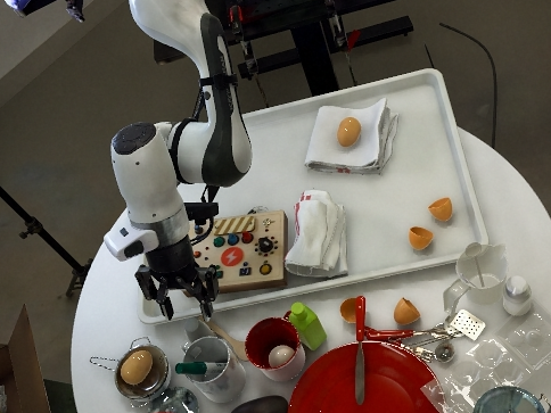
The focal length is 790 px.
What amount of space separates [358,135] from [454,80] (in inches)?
44.55

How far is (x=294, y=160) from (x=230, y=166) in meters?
0.416

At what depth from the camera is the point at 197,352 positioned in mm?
1331

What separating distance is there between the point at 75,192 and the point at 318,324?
1.607 metres

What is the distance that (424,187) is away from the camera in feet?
4.877

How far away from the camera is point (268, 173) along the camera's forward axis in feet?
5.258

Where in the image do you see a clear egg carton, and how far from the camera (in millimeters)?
[525,328], 1267 millimeters

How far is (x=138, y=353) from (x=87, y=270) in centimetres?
88.5

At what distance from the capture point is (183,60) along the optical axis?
2947 mm

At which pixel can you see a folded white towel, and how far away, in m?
(326,149), 1.557 m

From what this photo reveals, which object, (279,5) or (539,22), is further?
(539,22)

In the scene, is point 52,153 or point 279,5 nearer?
point 279,5

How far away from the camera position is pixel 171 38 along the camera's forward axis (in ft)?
3.912

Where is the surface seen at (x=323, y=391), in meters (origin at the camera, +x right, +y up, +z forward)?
(0.080, -0.308, 1.313)

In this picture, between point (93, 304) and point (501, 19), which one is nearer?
point (93, 304)

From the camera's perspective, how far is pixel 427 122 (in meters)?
1.568

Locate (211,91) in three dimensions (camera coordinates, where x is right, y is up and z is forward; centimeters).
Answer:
(-9.6, 17.2, 119.6)

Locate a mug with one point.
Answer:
[255, 346]

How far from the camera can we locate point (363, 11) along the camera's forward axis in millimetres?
2844

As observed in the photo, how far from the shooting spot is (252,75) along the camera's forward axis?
9.016 ft
